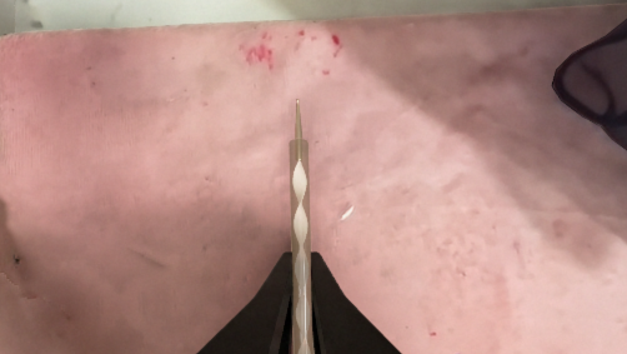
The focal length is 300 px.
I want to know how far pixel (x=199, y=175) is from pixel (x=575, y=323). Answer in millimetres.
around 164 millimeters

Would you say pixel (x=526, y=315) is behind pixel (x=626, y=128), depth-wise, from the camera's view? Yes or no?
yes

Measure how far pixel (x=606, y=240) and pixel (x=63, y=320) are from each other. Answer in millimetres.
around 223 millimeters

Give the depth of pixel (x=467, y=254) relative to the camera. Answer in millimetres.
around 124 millimeters

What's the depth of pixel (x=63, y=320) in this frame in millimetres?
around 120 millimeters

